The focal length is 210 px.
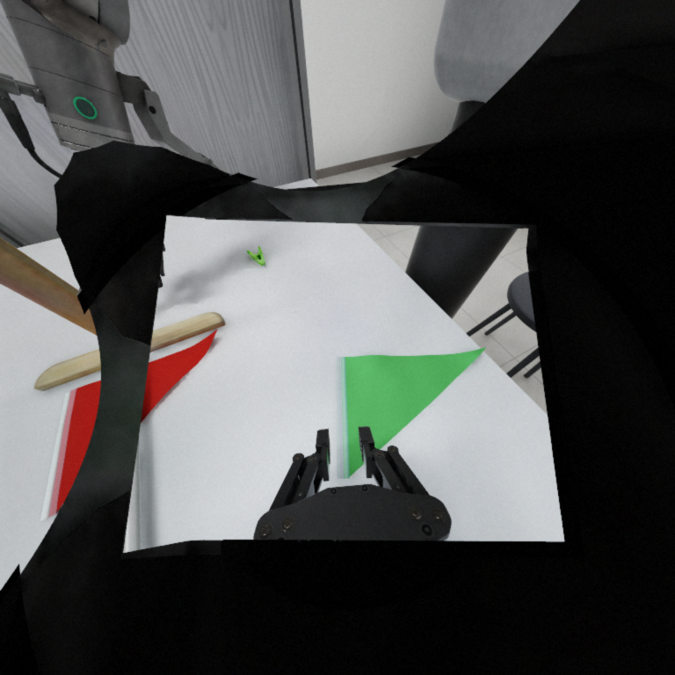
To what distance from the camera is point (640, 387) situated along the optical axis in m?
0.014

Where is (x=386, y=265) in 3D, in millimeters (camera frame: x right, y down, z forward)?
(87, -128, 376)

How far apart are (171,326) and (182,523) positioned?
9.25 inches

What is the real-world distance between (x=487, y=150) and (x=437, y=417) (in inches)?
10.57

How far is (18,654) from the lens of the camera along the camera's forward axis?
8mm

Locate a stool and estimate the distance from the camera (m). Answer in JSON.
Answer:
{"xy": [520, 283], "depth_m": 0.732}

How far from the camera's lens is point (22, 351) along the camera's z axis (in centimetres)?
29.5

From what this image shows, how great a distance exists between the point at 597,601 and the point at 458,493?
256 millimetres

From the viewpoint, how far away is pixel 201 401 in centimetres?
25.3

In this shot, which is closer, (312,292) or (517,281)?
(312,292)

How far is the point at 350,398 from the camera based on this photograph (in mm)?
250

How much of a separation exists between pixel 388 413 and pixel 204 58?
0.714m

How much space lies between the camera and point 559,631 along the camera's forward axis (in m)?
0.011

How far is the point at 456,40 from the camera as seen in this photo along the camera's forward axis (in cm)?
18.5

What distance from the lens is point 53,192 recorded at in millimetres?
441

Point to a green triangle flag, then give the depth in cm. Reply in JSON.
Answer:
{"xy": [379, 380], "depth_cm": 26.0}

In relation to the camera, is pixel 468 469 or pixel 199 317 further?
pixel 199 317

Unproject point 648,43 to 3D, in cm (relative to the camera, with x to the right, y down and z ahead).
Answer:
(1.4, -1.3, 0.9)

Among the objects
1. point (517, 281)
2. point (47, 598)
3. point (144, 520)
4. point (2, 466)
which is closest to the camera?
point (47, 598)
